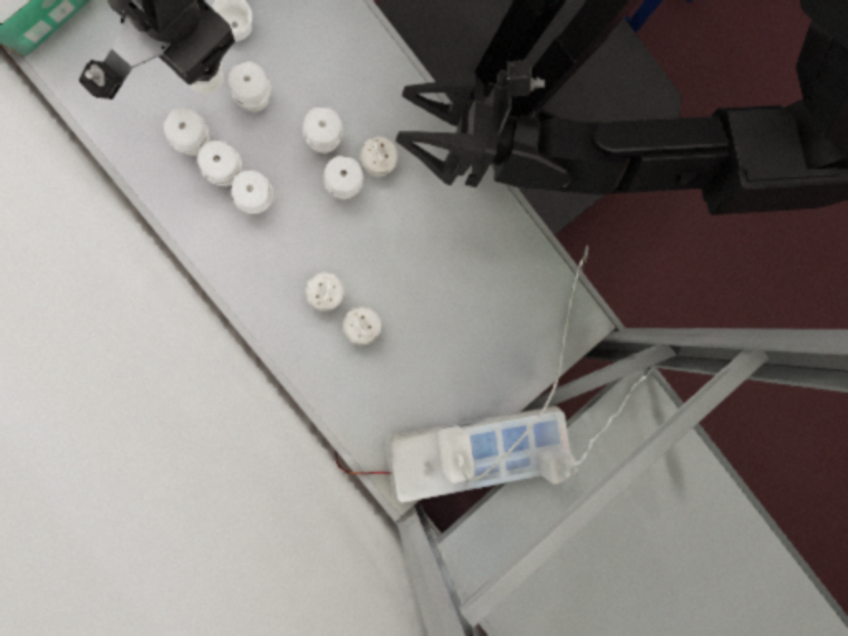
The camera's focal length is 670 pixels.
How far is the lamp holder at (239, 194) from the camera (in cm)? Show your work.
Real span ≈ 5.1 cm
Edge pixels: (252, 171), (252, 213)
Span in the image = 213 − 171 = 42 px
Depth = focal length × real span / span in the image = 670 × 5.1 / 42 = 81.4 cm
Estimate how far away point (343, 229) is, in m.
0.89
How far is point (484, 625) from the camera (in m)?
0.91
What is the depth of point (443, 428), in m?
0.89
